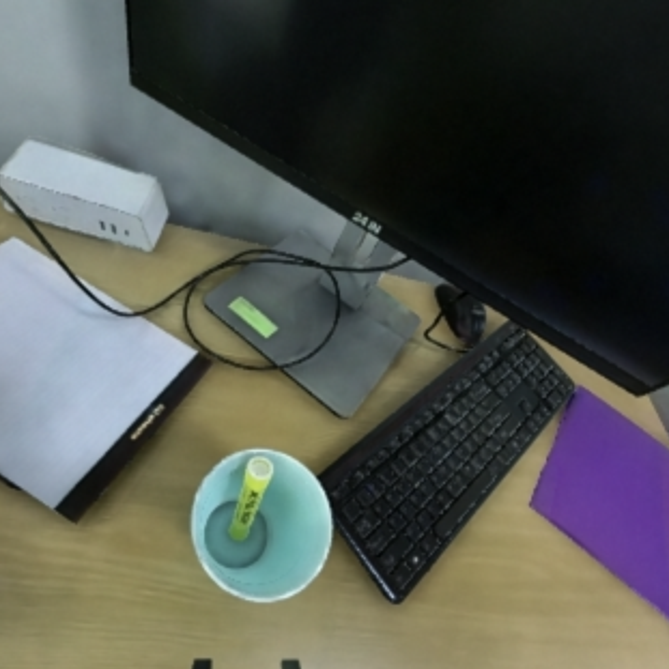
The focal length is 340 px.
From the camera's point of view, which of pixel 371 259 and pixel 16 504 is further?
pixel 371 259

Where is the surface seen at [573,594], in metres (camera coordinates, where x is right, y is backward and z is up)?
(0.249, -0.397, -0.298)

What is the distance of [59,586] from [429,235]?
421 mm

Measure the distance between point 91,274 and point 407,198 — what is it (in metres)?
0.363

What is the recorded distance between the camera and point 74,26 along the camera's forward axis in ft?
1.263

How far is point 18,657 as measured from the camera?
0.157 meters

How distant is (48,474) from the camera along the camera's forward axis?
8.86 inches

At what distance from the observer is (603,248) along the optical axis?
29.6 cm

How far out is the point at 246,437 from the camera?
34.2 cm

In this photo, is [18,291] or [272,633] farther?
[18,291]

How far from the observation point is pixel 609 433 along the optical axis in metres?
0.565

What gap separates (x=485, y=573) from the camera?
0.367 meters

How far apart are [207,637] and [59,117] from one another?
25.00 inches

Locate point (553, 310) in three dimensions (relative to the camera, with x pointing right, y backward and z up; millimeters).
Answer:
(157, -326, 6)

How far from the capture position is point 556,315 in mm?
327

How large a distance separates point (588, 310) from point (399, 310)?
25.9 cm
